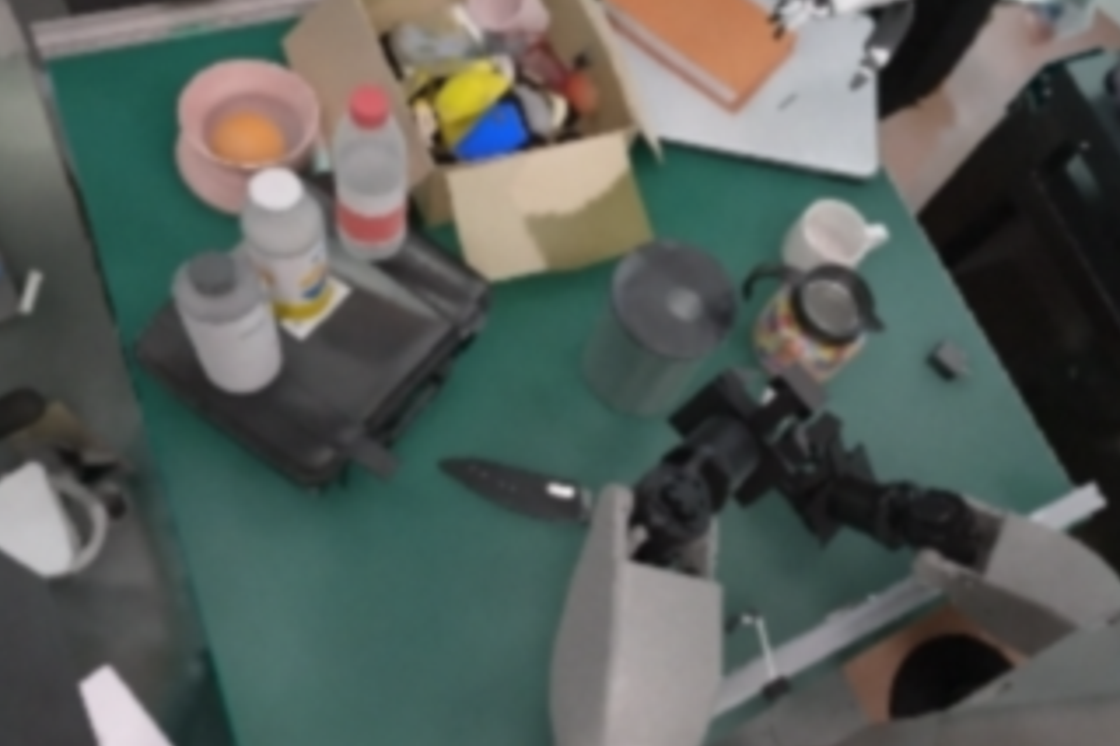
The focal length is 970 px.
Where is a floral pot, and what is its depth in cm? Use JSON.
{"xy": [817, 334], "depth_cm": 106.7}
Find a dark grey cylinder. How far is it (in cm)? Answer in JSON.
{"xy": [621, 380], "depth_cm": 101.6}
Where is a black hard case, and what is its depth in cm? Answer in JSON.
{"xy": [337, 425], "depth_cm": 88.0}
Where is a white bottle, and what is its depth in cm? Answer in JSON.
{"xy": [229, 302], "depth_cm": 73.6}
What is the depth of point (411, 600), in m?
0.96
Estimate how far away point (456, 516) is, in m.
1.00
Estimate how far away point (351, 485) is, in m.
0.98
